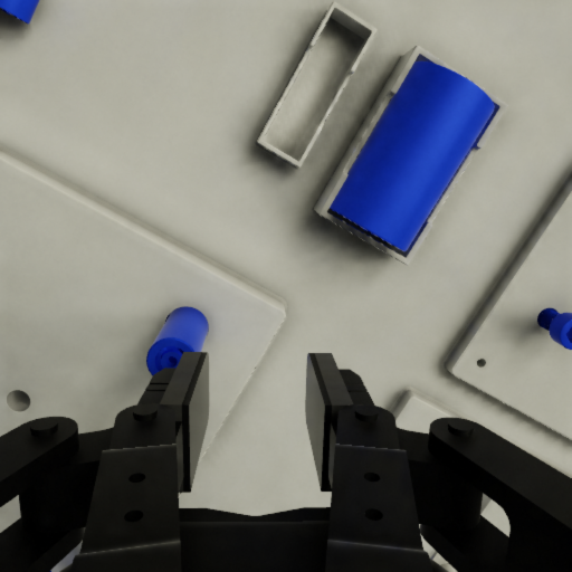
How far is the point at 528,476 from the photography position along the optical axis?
0.299 feet

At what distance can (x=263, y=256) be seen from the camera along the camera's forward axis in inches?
8.33

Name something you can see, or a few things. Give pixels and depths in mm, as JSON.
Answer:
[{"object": "blue thick cylinder", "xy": [370, 198], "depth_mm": 177}]

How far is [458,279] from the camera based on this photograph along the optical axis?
0.715ft

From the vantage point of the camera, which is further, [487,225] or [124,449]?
[487,225]

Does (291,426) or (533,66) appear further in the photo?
(291,426)

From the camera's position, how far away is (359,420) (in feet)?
0.36

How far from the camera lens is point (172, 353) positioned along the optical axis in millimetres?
167

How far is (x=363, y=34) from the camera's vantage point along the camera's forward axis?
19.0 cm

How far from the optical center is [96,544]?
66mm

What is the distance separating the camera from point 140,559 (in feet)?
0.20

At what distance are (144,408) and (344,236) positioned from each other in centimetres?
12.4

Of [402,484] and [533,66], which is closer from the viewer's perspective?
[402,484]

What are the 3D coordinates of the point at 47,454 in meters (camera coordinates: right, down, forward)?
(-0.043, 0.030, 0.095)

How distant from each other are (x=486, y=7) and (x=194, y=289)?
15.1cm

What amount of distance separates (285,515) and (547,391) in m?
0.18

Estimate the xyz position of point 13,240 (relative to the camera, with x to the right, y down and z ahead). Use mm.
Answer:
(-100, -17, 192)

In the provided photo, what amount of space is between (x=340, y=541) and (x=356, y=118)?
167 mm
